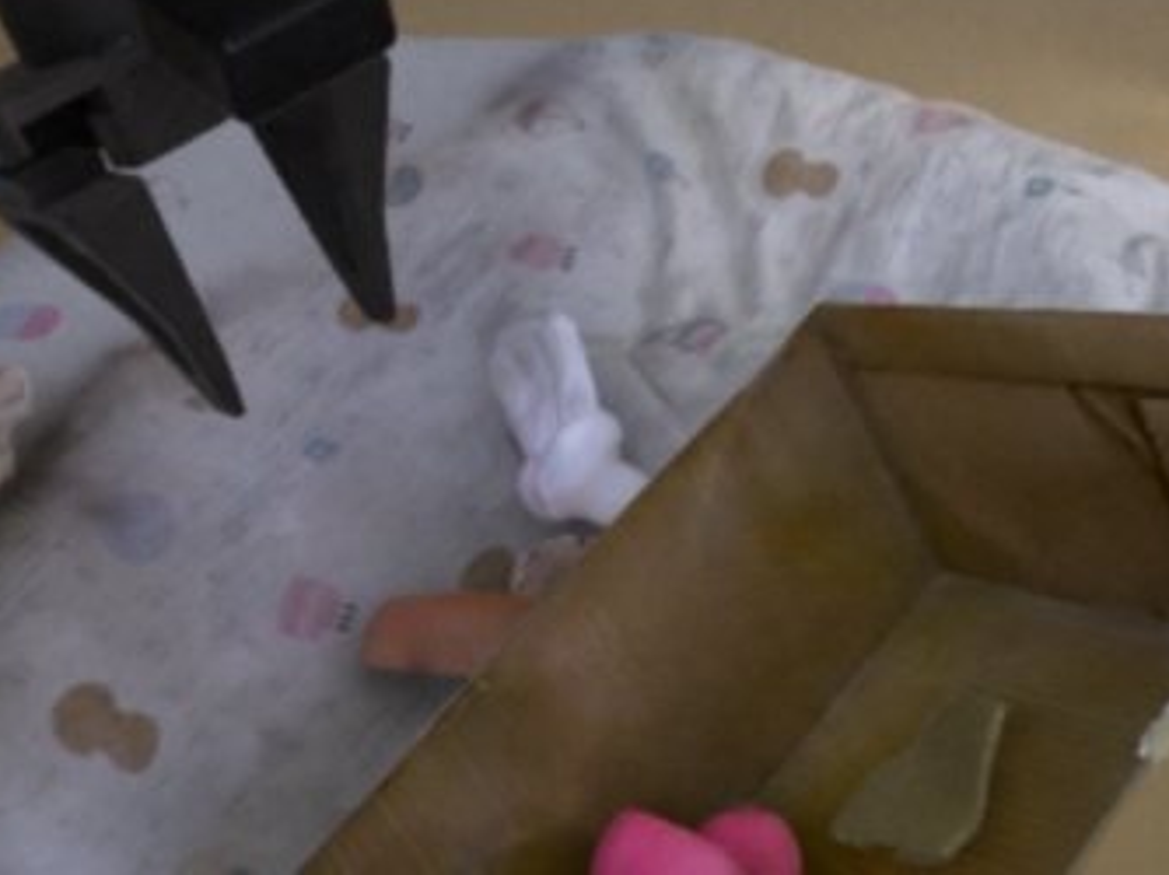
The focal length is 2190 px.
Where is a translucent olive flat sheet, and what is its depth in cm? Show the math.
Pixel: (904, 813)
Opposite edges: (885, 844), (1006, 707)
Apparent size = √((1006 - 885)² + (844 - 707)²) = 183 px
Physical size ≈ 4.6 cm
Depth = focal length × physical size / apparent size = 2190 × 4.6 / 183 = 55.0 cm
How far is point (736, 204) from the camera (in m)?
0.764
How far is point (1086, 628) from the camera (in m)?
0.594
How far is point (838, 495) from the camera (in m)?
0.602
